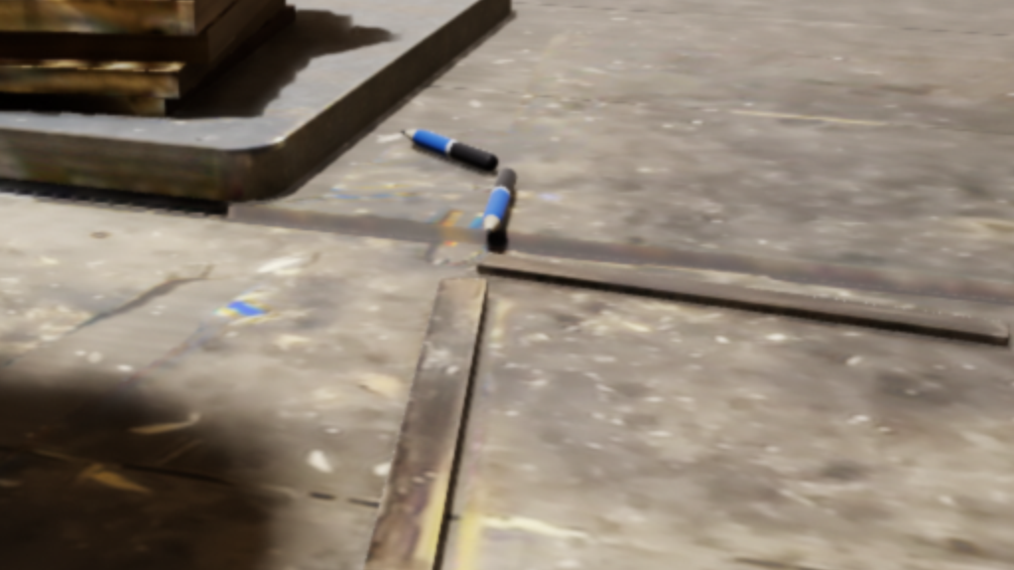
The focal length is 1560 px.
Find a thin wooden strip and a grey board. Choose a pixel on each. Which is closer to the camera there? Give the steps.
Thin wooden strip: pixel (409, 503), depth ≈ 37.3 cm
Grey board: pixel (290, 114), depth ≈ 60.7 cm
Compare the depths: 37.3 < 60.7
Answer: thin wooden strip
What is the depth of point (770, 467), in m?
0.40
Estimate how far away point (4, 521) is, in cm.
37.7
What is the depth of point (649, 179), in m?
0.60
